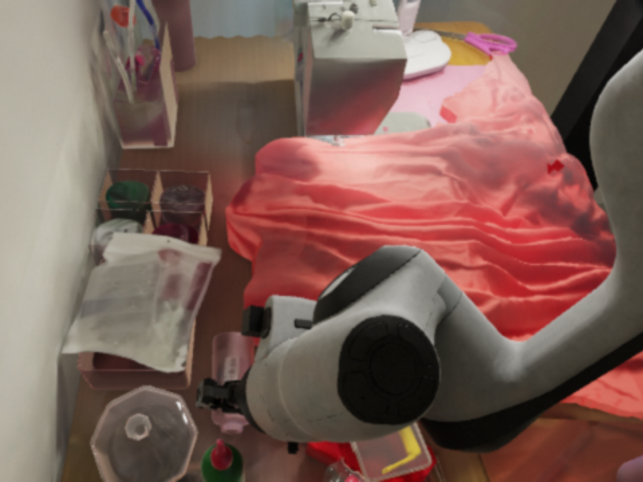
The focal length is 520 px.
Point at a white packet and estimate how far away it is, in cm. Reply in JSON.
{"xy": [152, 332], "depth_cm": 62.3}
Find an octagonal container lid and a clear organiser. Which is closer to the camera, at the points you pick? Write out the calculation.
Octagonal container lid: at (131, 423), depth ≈ 55.2 cm
Clear organiser: at (154, 97), depth ≈ 86.3 cm
Depths: 55.2 < 86.3
Closer to the camera: octagonal container lid
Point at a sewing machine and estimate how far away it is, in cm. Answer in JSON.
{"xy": [370, 63], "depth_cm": 62.5}
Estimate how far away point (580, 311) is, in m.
0.368
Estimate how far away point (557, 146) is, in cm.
89.7
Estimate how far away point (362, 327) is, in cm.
33.5
